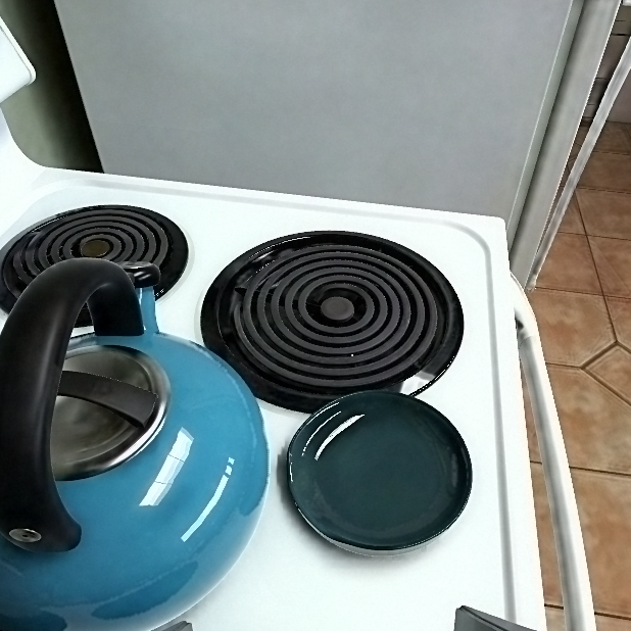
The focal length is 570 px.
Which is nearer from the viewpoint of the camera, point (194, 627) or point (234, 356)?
point (194, 627)

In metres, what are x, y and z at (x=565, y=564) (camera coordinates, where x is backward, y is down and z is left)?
(-0.436, 0.196, -0.196)

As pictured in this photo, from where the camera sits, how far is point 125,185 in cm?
68.8

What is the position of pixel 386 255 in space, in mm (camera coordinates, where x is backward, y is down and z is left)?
(-583, -62, -74)

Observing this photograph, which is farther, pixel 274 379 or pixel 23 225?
pixel 23 225

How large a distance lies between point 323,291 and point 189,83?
18.40 inches

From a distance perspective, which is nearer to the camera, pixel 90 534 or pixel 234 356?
pixel 90 534

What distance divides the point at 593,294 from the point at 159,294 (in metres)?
1.734

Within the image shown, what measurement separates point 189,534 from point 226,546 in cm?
2.9

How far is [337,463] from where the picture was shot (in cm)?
41.7

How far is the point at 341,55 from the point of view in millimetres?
767

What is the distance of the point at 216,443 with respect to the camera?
1.068 feet

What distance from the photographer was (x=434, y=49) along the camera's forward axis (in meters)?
0.739

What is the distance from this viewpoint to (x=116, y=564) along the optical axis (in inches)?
11.24

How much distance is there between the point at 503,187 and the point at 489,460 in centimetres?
54.9

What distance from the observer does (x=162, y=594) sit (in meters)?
0.299

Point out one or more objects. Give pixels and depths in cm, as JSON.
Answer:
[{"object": "blue kettle", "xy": [203, 505], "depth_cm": 30.8}, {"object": "oven door handle", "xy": [526, 339], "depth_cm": 59.6}, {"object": "dark teal round dish", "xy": [354, 482], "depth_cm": 40.5}, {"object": "refrigerator", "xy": [539, 195], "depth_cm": 85.1}]

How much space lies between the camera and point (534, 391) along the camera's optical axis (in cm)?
55.6
